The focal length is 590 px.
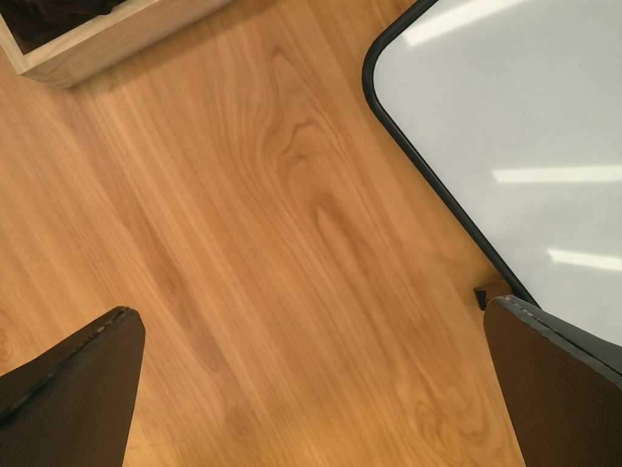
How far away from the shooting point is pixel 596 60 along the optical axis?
22.8 cm

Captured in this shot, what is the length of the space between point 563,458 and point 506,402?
2.9 cm

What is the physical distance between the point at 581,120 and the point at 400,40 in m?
0.083

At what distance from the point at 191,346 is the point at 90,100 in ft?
0.471

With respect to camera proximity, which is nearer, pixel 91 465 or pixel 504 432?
pixel 91 465

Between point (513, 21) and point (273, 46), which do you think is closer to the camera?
point (513, 21)

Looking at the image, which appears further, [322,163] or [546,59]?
[322,163]

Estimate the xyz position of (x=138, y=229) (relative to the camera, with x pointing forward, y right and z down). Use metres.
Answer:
(0.319, -0.094, -0.002)

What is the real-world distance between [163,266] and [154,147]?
65 mm

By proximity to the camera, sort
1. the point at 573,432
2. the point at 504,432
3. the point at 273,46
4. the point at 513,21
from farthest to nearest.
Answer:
the point at 504,432 → the point at 273,46 → the point at 513,21 → the point at 573,432

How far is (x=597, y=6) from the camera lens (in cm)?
22.0

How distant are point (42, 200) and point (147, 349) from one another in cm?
9.9

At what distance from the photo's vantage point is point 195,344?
0.326 metres

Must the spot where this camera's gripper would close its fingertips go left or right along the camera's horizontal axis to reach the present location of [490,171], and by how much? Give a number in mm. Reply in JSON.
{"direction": "right", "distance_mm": 83}

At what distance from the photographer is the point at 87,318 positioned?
0.324m

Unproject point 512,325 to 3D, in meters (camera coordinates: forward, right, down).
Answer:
(0.130, 0.045, 0.021)

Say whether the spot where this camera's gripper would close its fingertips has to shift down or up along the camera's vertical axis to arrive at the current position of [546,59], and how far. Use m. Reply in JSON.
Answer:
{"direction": "up", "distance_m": 0.085}

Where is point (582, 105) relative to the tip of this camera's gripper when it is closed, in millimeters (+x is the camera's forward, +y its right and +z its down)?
(94, 111, -67)

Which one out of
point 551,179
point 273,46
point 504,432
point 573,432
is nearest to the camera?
point 573,432

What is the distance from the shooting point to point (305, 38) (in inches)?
12.18

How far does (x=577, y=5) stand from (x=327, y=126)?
0.437 feet

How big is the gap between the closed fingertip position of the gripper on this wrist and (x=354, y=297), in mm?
183

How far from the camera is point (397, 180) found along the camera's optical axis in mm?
317

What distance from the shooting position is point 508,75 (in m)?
0.245

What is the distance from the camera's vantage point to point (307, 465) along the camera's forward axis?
0.333 metres

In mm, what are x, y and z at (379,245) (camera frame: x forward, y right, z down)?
(321, 37, 7)

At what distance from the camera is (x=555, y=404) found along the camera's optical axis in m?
0.111
